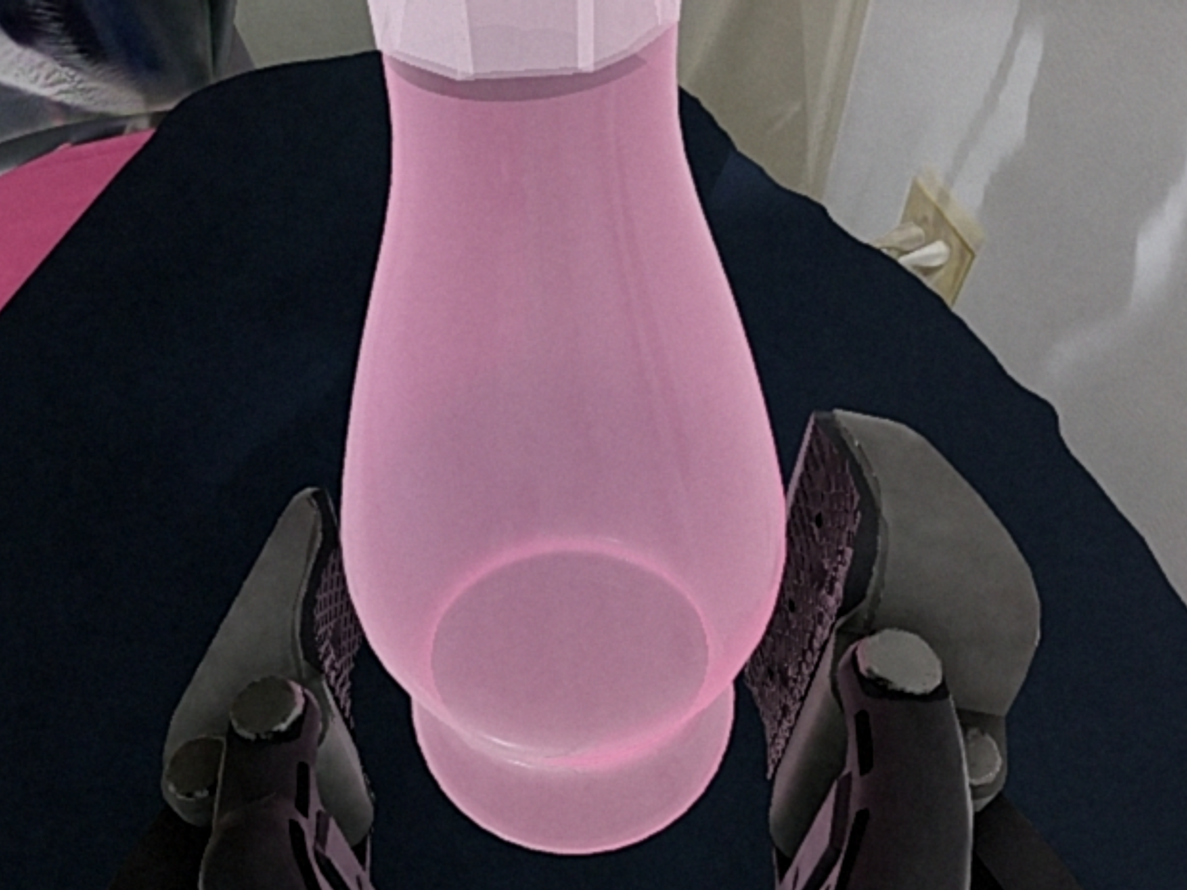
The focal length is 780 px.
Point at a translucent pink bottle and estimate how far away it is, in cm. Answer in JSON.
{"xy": [565, 226], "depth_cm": 6.3}
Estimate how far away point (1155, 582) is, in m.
0.20
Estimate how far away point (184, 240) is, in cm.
33.3
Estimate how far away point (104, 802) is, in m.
0.19
